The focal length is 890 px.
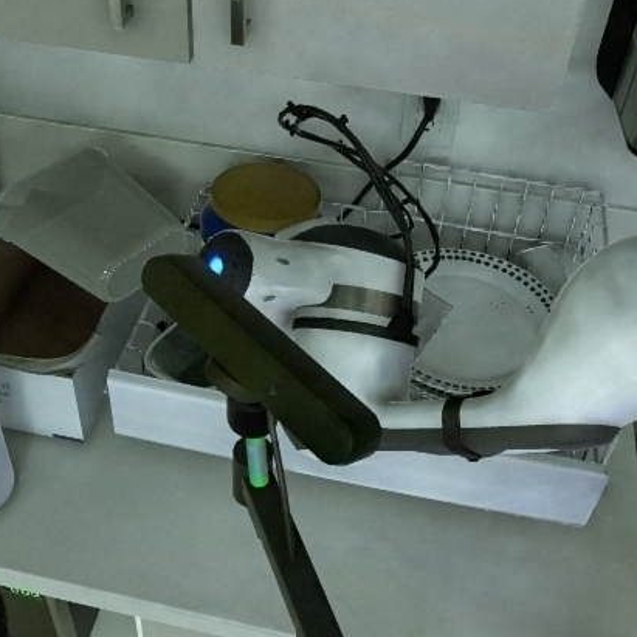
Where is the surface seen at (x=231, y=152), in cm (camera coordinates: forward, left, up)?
(128.8, 12.8, 24.5)

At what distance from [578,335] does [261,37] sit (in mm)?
430

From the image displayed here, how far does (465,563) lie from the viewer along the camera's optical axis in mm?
1013

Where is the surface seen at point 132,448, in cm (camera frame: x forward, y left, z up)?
(108.9, 22.9, -15.9)

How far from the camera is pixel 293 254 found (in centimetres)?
68.0

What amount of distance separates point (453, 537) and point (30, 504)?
1.599 ft

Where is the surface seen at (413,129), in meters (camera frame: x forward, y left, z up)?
(1.211, -0.129, 0.260)

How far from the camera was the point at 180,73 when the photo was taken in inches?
48.06

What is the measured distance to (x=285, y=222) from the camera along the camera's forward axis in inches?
45.24

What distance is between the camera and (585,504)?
0.986 meters

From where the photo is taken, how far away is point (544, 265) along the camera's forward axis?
1.230m

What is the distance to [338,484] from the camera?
1.074 m

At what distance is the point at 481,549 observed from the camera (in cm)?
102.6

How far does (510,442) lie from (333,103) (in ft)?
2.436

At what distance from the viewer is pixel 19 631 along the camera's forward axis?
1209 mm
